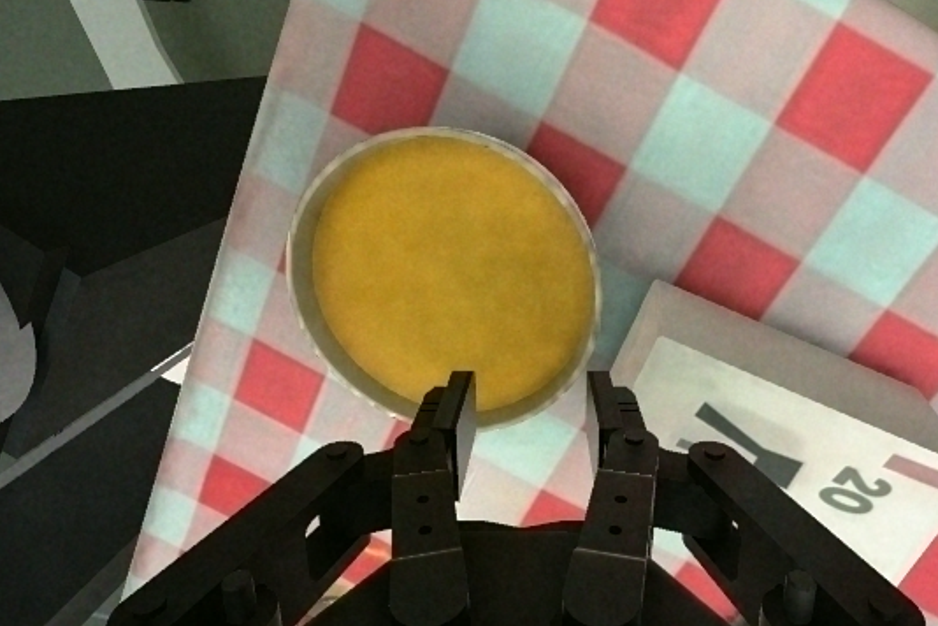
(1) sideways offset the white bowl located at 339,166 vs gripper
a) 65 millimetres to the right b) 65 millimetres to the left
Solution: b)
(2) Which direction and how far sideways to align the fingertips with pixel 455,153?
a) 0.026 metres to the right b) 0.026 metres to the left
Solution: b)
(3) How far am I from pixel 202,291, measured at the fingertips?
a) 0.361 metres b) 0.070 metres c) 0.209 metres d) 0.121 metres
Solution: a)
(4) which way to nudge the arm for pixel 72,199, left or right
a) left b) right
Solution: a)
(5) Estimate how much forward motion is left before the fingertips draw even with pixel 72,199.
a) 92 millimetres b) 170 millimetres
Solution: b)
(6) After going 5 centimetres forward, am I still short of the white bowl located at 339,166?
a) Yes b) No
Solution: b)
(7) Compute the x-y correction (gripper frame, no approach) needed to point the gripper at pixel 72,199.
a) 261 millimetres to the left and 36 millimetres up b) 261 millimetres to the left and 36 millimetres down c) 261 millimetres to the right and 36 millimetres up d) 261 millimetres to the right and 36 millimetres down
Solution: a)
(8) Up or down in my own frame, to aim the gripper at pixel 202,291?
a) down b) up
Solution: a)
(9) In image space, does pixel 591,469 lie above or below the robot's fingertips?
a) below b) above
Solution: a)
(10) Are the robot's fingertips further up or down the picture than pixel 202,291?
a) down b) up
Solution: a)
